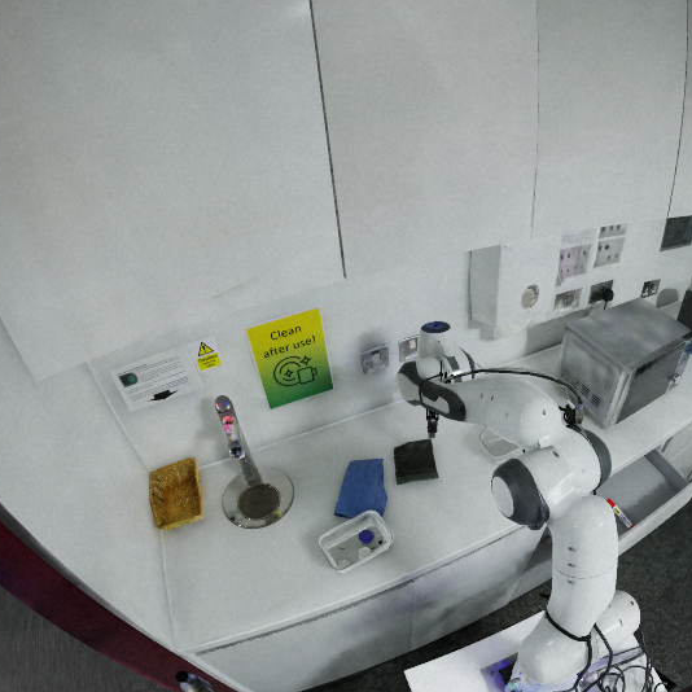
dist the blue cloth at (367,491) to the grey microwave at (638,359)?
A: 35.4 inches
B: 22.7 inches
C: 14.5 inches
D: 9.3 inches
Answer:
A
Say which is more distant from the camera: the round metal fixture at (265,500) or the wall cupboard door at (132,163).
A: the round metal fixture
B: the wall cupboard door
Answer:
A
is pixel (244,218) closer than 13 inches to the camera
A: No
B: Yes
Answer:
A
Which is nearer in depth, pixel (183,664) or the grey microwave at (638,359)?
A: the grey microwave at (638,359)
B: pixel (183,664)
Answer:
B
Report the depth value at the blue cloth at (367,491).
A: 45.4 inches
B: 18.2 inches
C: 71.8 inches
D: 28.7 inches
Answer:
A
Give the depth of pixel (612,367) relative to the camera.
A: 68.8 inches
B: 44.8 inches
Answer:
B
